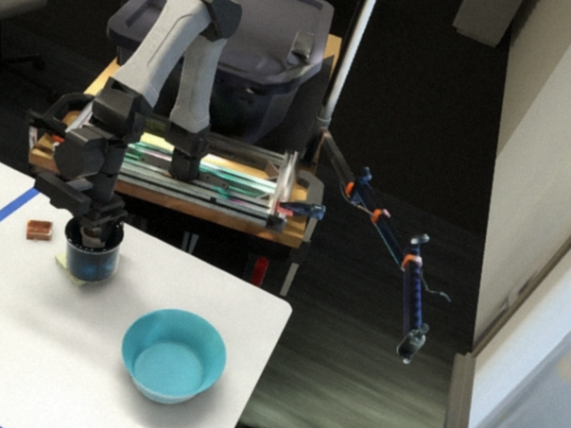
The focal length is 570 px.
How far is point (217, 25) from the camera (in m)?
0.96
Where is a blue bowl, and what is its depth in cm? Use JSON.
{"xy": [164, 366], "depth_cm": 100.0}
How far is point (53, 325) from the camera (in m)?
1.01
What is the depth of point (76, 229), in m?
1.07
